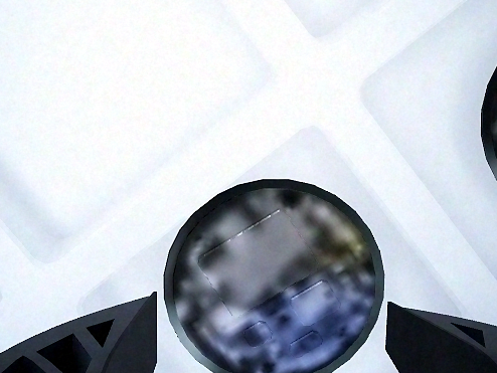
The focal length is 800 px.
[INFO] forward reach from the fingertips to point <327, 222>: 1.8 cm
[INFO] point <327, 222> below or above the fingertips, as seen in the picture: above
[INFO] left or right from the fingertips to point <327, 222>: right
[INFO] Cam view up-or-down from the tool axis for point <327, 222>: up
